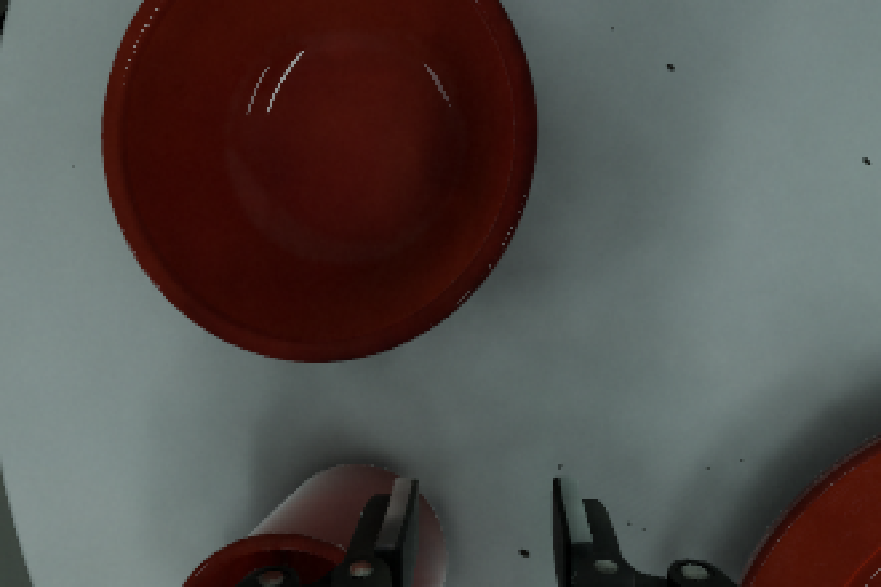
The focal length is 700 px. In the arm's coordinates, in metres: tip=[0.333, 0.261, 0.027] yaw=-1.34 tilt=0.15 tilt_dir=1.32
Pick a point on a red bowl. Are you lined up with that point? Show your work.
Red bowl: pixel (273, 190)
Where the gripper would land: (521, 394)
Offset right in the image: about -0.111 m
Offset up in the image: about 0.089 m
Image right, in the arm's axes = (cos(yaw), sin(yaw)) = (cos(-1.34), sin(-1.34)) = (0.229, -0.973)
Image up, in the arm's axes = (-sin(yaw), cos(yaw)) = (0.973, 0.229)
Move = offset right * image right + offset up * image up = -0.111 * (0.229, -0.973) + 0.089 * (0.973, 0.229) = (0.061, 0.128) m
New position = tip + move = (0.333, 0.261) + (0.061, 0.128) = (0.394, 0.389) m
Distance to move = sqrt(0.061^2 + 0.128^2) = 0.142 m
Lined up (within 0.02 m)? 0.142 >= 0.02, so no
